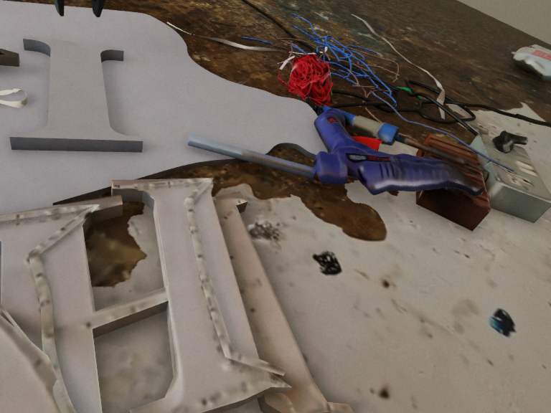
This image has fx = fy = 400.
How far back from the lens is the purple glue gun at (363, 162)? 43.9 cm
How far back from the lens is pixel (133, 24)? 61.4 cm
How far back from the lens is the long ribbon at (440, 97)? 75.2 cm
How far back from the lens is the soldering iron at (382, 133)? 53.6 cm
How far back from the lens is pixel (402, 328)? 34.5 cm
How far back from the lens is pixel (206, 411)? 23.3 cm
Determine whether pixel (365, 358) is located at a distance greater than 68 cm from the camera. Nope
